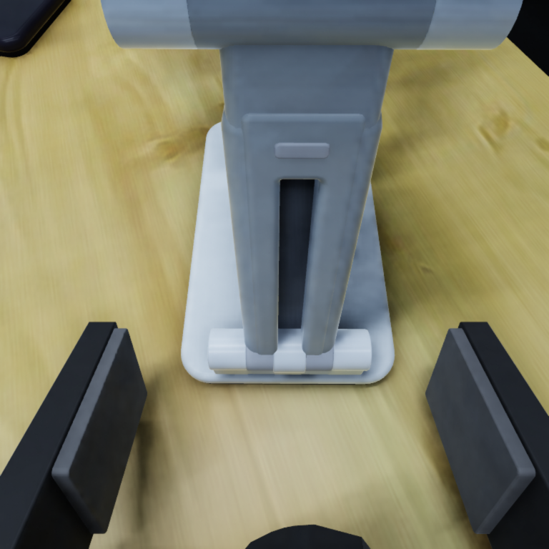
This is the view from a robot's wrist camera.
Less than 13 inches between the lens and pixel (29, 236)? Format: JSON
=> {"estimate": true}
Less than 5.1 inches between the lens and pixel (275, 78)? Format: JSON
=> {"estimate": true}
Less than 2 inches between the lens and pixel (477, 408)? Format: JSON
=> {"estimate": false}
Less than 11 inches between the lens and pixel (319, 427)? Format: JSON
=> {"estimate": true}
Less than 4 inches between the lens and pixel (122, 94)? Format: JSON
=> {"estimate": false}
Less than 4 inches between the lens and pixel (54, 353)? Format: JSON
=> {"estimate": false}
